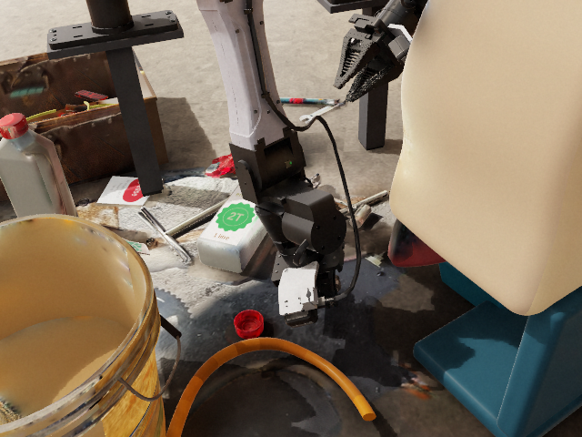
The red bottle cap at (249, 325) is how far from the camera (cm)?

88.4

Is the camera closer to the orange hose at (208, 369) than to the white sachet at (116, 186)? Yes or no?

Yes.

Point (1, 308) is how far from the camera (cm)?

68.0

